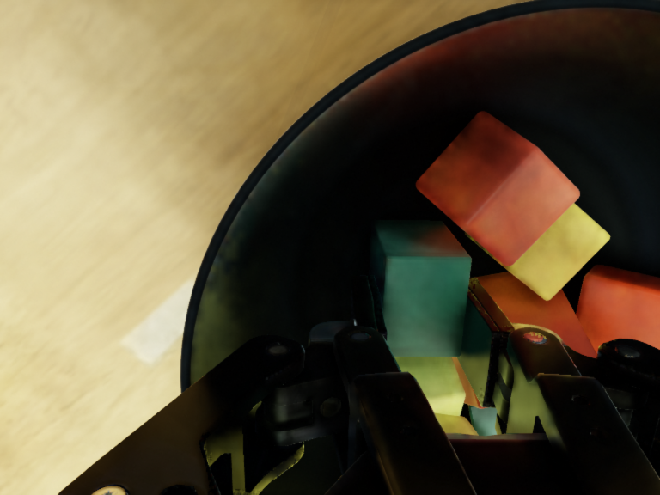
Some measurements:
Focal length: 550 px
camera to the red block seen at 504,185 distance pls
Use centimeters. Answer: Maybe 13.9 cm.
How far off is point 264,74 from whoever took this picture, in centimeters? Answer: Estimated at 16.6 cm.
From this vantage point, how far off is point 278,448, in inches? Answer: Its depth is about 4.8 in.
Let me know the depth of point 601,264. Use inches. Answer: 7.5 in or so.
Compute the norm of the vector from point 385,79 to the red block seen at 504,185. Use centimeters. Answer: It's about 4.1 cm.
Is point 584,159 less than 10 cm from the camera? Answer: no
